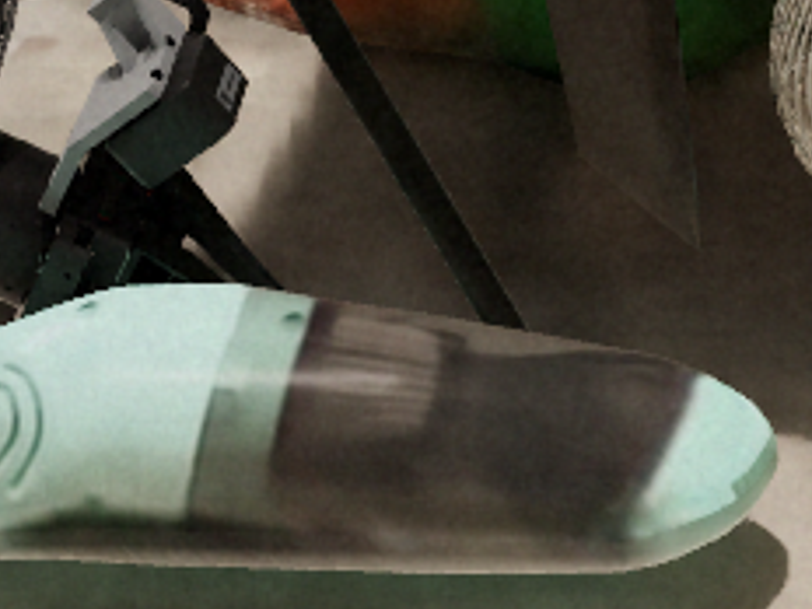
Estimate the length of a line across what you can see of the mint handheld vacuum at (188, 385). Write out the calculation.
True span ≈ 9.1 cm
Edges: (186, 283), (192, 566)
Apparent span = √((192 - 186)² + (566 - 283)²) = 283 px
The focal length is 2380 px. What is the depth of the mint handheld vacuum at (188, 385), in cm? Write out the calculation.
Depth = focal length × true span / apparent span = 2380 × 9.1 / 283 = 76.5 cm
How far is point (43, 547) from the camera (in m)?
0.76
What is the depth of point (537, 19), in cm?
104.4
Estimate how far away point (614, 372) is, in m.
0.72
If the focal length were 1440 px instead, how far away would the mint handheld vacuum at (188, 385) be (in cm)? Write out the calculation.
Depth = focal length × true span / apparent span = 1440 × 9.1 / 283 = 46.3 cm
